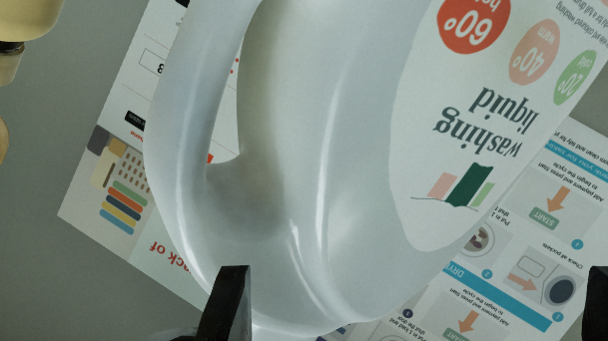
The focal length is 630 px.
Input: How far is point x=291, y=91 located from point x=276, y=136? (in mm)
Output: Roughly 23 millimeters.
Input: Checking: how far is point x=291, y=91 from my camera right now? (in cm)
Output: Somewhere near 23.9 centimeters.
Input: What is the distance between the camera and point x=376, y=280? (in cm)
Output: I'd say 28.0 centimeters.
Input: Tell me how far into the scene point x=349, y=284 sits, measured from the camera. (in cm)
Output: Roughly 27.3 centimeters from the viewpoint.
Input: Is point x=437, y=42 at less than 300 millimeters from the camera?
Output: Yes
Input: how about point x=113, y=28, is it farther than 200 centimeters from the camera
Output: No
